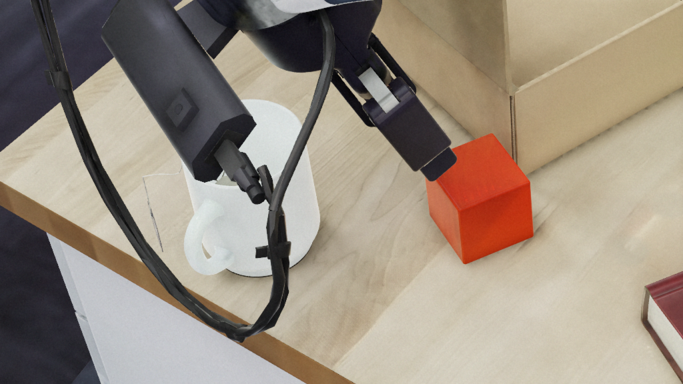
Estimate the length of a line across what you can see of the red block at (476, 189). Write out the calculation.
Physical size ≈ 7.2 cm
Opposite edges: (458, 146), (501, 249)
Size in the image = √((501 - 458)² + (249 - 146)²) = 112 px
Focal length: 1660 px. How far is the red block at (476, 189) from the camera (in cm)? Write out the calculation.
Depth = focal length × physical size / size in the image = 1660 × 7.2 / 112 = 106.7 cm
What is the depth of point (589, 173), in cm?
110.2
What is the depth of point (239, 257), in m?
1.05
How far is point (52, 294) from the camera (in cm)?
227.1
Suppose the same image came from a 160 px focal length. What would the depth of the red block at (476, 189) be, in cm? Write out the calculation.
Depth = focal length × physical size / size in the image = 160 × 7.2 / 112 = 10.3 cm
